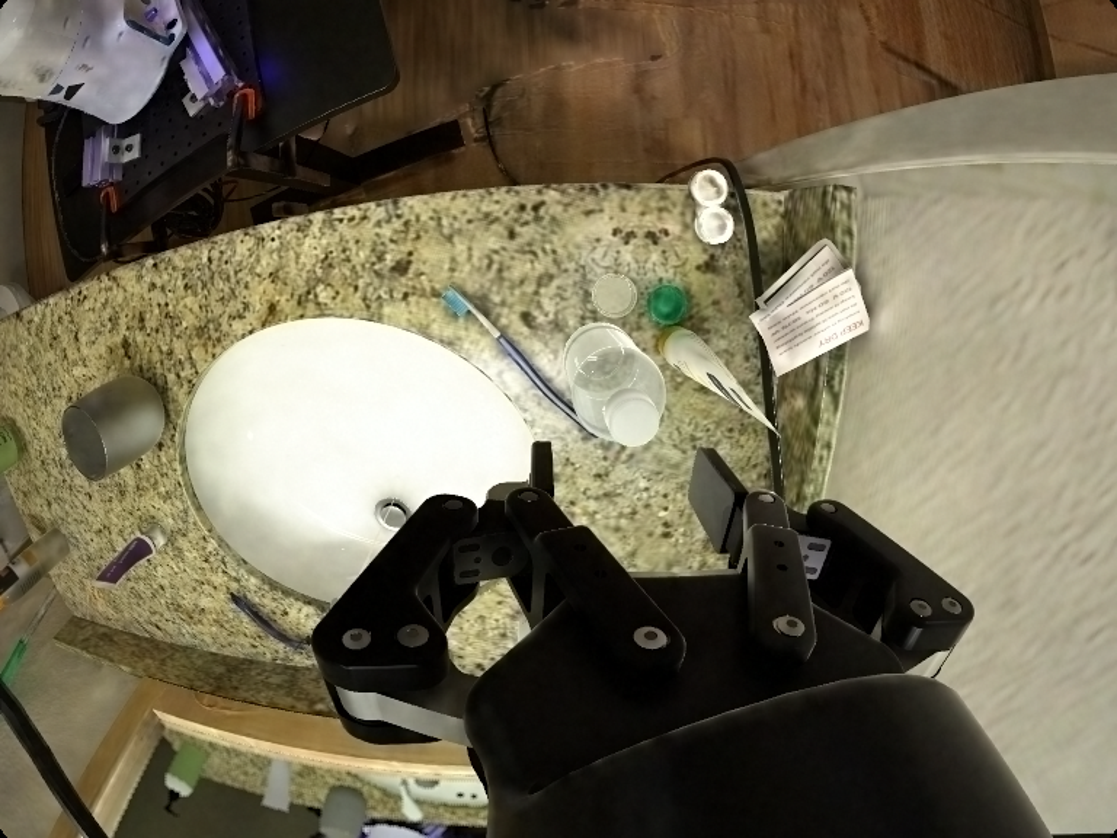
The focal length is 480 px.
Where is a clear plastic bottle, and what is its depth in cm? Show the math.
Location: (607, 367)
Edge pixels: (571, 399), (648, 357)
Apparent size = sqrt((648 - 571)**2 + (399 - 357)**2) = 88 px
Real size ~ 5.4 cm
Depth = focal length * real size / apparent size = 480 * 5.4 / 88 = 29.5 cm
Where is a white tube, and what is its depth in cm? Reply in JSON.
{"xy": [700, 361], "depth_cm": 28.7}
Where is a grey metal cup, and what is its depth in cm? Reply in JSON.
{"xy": [118, 440], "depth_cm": 31.2}
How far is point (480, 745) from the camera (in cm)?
5.8
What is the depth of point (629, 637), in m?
0.07
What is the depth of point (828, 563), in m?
0.12
